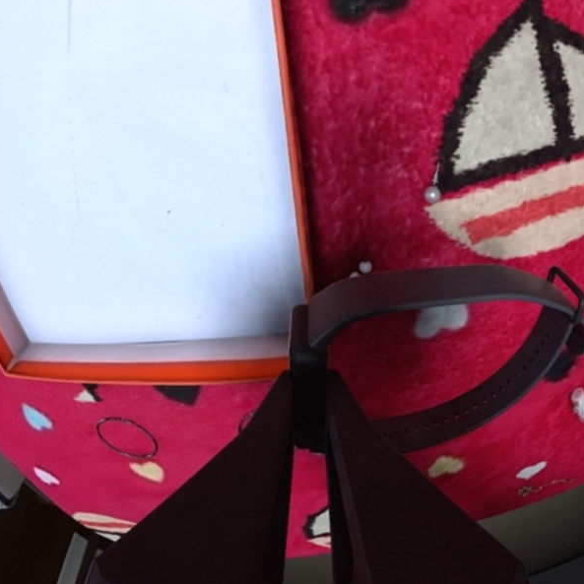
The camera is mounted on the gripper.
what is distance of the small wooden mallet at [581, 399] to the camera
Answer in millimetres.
about 221 mm
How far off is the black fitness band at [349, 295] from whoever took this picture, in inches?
about 3.8 in
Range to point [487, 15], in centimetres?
about 11.4 cm
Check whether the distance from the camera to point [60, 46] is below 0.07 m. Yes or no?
no
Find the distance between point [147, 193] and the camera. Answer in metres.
about 0.158 m
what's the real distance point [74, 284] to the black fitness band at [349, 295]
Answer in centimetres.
about 15.7 cm
